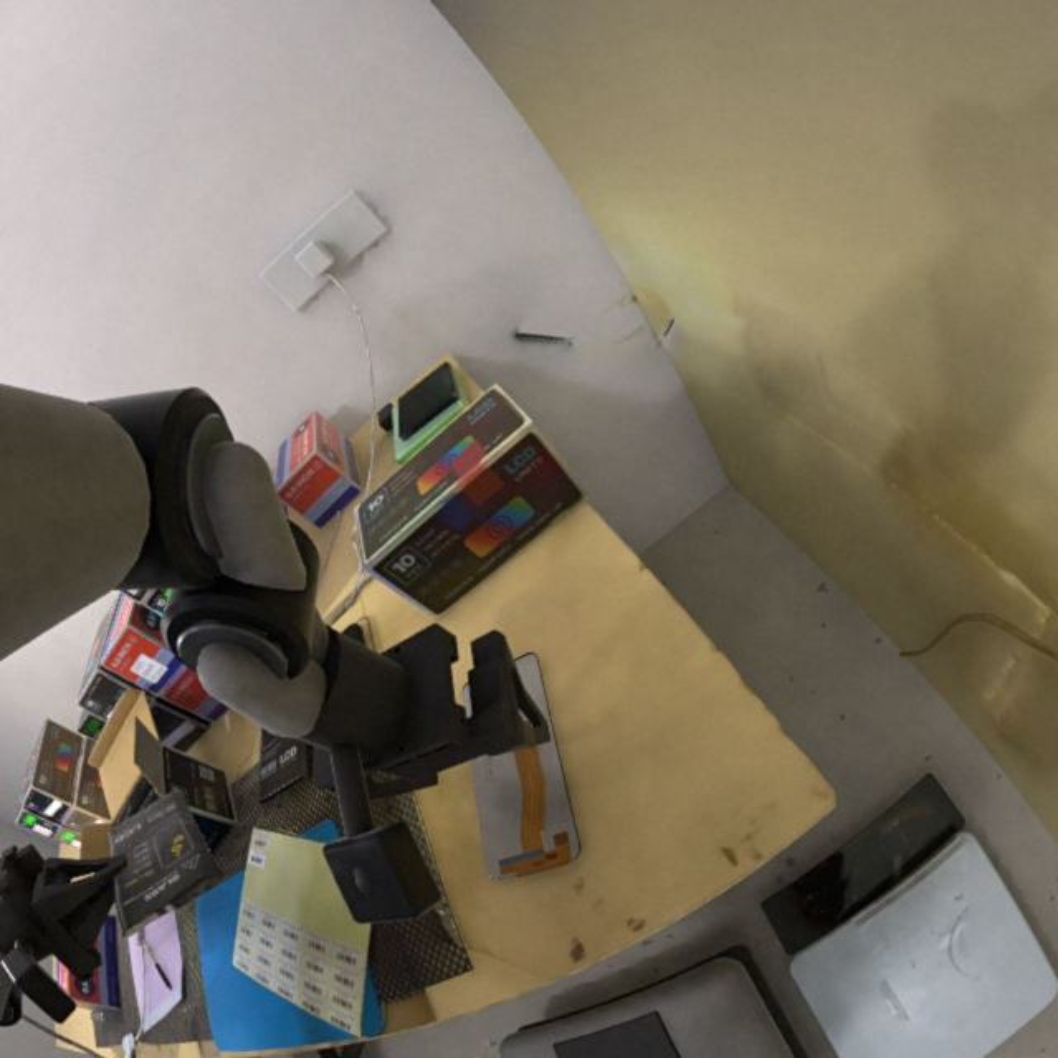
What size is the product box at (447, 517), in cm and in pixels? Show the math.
Actual span ≈ 18.1 cm
Opposite edges: (375, 578), (545, 436)
Apparent span = √((545 − 375)² + (578 − 436)²) = 222 px
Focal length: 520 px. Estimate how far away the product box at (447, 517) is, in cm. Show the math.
Distance from the camera = focal length × actual span / apparent span = 520 × 18.1 / 222 = 42.4 cm
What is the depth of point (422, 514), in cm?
39.9
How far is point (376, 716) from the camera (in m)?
0.22
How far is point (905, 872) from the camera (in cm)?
55.4
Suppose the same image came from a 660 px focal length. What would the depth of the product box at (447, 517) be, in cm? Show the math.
Distance from the camera = focal length × actual span / apparent span = 660 × 18.1 / 222 = 53.8 cm
